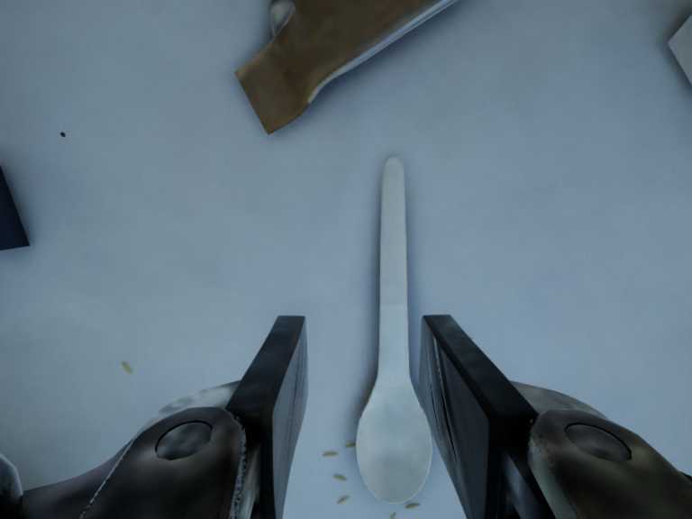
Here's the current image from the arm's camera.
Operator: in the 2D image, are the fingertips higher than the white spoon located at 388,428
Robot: Yes.
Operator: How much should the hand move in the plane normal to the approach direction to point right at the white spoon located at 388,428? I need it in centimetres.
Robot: 1.5 cm to the right and 6.5 cm down, roughly.
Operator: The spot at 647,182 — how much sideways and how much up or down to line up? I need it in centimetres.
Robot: It needs 11.4 cm to the right and 4.7 cm up.
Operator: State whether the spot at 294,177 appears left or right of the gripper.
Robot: My answer: left.
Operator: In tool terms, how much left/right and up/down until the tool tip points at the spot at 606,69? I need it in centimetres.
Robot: 9.1 cm to the right and 8.7 cm up to line up with the spot at 606,69.
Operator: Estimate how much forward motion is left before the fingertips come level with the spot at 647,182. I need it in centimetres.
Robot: About 5.1 cm.
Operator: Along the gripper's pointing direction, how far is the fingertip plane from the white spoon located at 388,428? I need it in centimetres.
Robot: Something like 5.5 cm.
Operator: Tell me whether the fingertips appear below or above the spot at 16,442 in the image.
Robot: In the image, the fingertips are above the spot at 16,442.
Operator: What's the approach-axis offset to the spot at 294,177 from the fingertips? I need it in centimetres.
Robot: Roughly 5.3 cm ahead of the tips.
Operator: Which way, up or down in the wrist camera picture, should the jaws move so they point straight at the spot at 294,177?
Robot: Up, in the camera frame.
